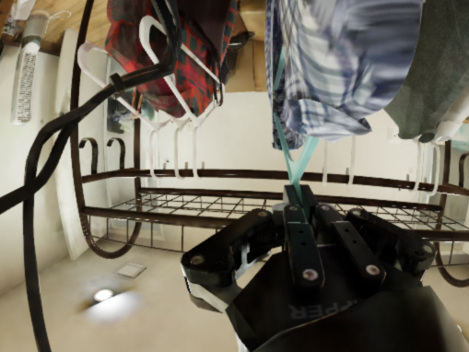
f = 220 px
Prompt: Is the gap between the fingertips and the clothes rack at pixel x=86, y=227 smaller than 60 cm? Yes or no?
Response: yes

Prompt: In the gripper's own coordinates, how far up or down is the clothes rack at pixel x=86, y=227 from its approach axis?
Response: 14.2 cm down

